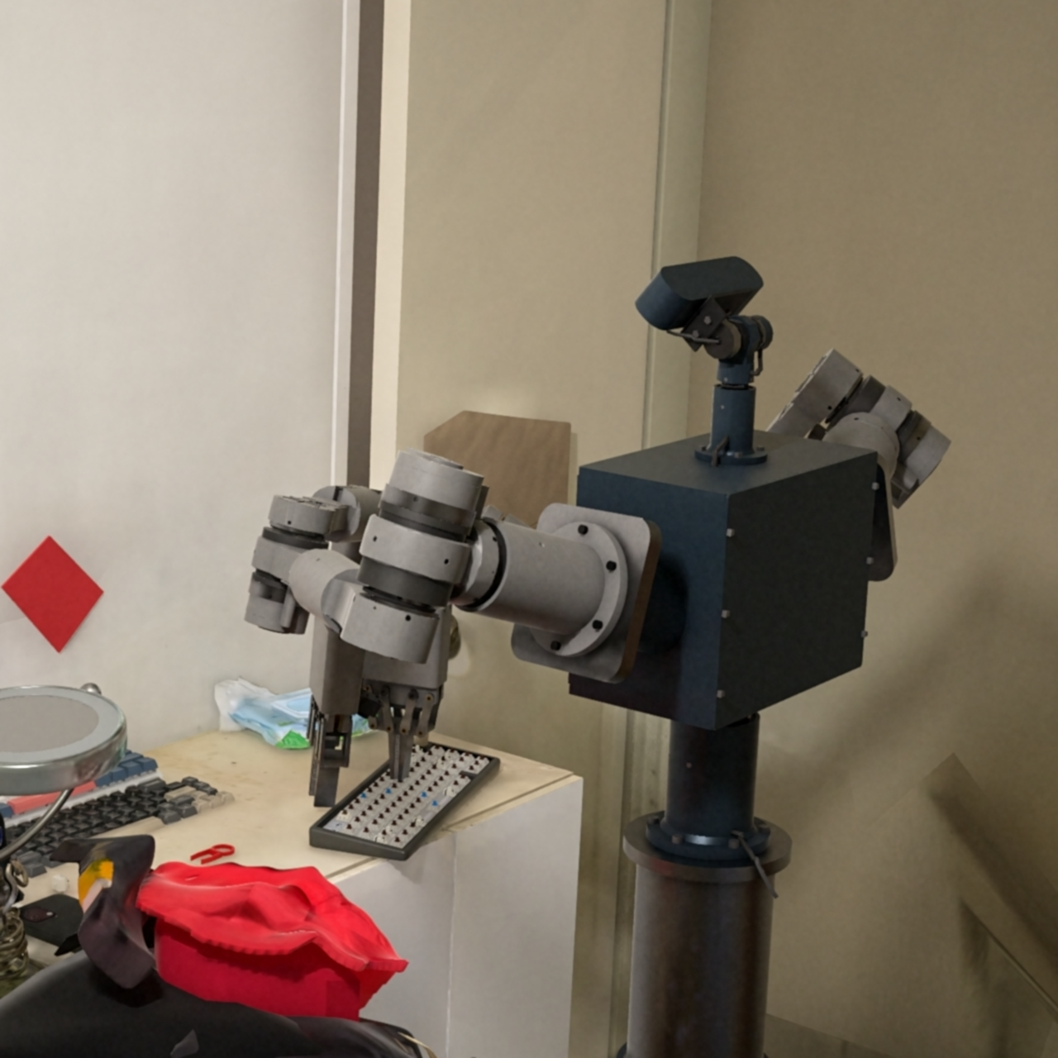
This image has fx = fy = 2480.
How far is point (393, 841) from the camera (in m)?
2.677
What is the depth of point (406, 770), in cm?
283.8
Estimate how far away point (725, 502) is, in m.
2.152
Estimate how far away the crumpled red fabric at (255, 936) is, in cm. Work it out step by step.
Actual size ≈ 21.2 cm
Opposite edges: (154, 928), (393, 949)
Apparent size = √((393 - 154)² + (949 - 928)²) = 240 px
Depth = focal length × actual size / apparent size = 2480 × 21.2 / 240 = 219.1 cm
